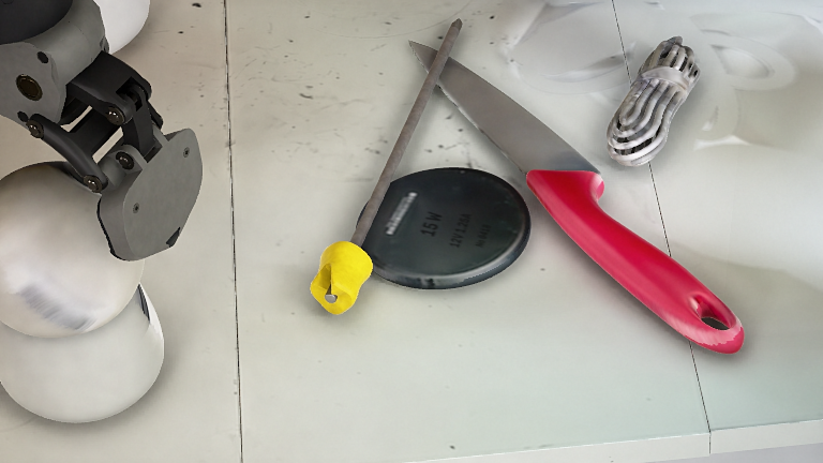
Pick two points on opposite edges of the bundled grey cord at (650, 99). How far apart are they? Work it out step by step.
Actual size ≈ 2.6 cm
Edge pixels: (630, 89), (675, 113)
Apparent size = √((675 − 630)² + (113 − 89)²) = 51 px
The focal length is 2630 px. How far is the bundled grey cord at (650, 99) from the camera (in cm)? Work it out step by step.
Distance from the camera = focal length × actual size ÷ apparent size = 2630 × 2.6 ÷ 51 = 134.1 cm
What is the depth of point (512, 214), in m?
1.292
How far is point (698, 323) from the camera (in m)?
1.215
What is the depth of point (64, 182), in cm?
115.7
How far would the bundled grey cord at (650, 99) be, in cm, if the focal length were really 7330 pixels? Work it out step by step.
Distance from the camera = focal length × actual size ÷ apparent size = 7330 × 2.6 ÷ 51 = 373.7 cm
